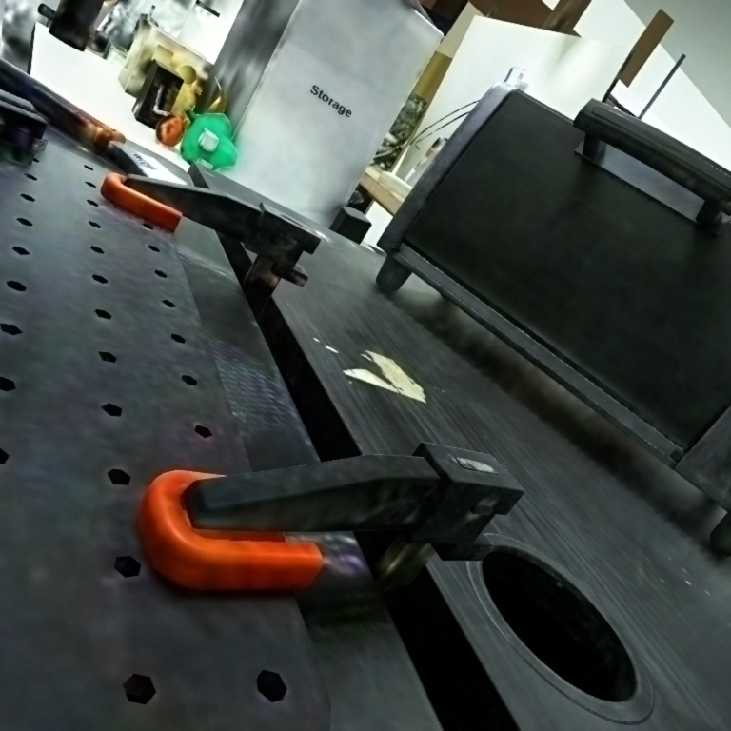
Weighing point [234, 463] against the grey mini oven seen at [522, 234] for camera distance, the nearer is point [234, 463].
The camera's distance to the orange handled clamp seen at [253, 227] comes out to 0.32 m.
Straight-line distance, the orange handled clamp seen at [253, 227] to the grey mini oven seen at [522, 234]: 0.27 m.
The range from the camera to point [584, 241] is 0.49 m.
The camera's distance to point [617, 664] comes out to 0.26 m.
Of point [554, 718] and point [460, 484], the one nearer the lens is point [460, 484].
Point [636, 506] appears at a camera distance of 0.44 m.
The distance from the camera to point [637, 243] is 0.47 m.
